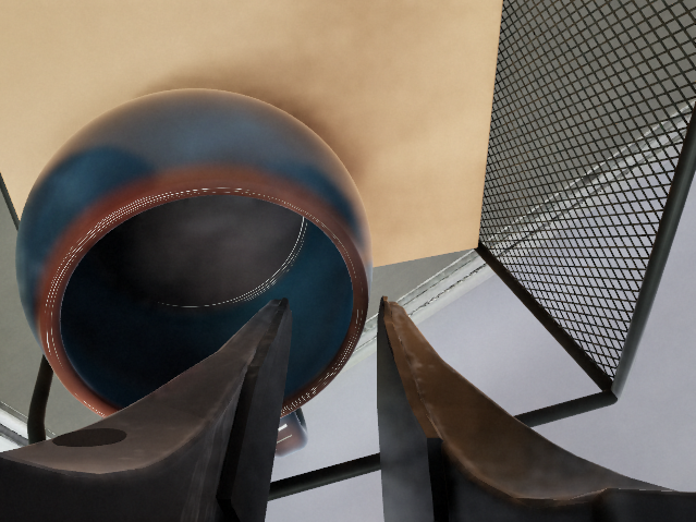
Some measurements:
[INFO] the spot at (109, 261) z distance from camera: 175 mm
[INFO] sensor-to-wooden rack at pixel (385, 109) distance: 181 mm
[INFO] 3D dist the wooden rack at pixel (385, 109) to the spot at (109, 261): 97 mm
